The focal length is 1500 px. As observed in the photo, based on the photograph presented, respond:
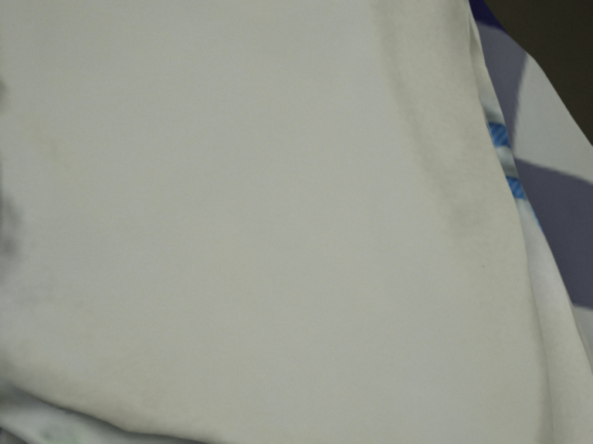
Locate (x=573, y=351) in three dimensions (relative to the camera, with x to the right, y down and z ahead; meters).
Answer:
(0.076, 0.036, 0.414)

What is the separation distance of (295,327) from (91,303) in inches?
2.05

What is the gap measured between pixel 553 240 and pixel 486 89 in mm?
59

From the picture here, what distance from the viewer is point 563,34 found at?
4.986 feet

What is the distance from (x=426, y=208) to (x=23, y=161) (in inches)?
4.19

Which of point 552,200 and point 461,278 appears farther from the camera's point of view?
point 552,200

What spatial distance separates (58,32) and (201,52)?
0.123ft

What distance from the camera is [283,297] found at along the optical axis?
1.202 ft

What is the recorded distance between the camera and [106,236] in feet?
1.160

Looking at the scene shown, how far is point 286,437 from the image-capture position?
0.350 metres

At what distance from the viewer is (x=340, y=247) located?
0.380 m

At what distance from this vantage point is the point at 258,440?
343mm

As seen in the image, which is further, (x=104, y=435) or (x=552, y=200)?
(x=552, y=200)

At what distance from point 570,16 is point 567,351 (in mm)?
1165

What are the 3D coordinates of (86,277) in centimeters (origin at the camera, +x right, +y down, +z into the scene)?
(-4.8, 1.3, 34.4)

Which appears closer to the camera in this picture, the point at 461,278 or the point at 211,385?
the point at 211,385

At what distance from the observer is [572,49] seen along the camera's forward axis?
1.517 meters

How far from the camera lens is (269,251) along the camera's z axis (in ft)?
1.215

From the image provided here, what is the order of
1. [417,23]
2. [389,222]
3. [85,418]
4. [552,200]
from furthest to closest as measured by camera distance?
[552,200]
[417,23]
[389,222]
[85,418]

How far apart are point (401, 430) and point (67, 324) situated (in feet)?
0.283

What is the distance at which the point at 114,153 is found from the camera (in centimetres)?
36.8

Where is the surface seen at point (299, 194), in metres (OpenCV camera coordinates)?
(0.001, -0.007, 0.381)

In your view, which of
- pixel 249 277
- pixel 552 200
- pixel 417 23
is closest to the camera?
pixel 249 277
